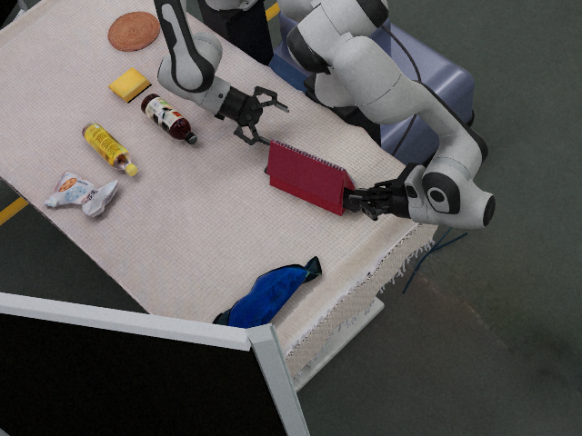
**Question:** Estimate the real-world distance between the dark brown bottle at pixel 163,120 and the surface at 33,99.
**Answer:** roughly 0.43 m

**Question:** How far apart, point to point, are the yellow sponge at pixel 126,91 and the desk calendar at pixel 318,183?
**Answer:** About 0.66 m.

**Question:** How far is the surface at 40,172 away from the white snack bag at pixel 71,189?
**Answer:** 0.14 m

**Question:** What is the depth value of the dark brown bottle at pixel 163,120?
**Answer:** Its depth is about 2.32 m.

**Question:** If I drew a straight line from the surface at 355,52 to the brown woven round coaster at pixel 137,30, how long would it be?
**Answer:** Looks like 1.08 m.

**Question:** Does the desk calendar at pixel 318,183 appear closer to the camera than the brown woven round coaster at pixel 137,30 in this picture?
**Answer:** yes

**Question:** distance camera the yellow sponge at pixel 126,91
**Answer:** 2.42 m.

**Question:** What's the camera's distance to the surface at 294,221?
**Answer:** Roughly 2.17 m from the viewpoint.

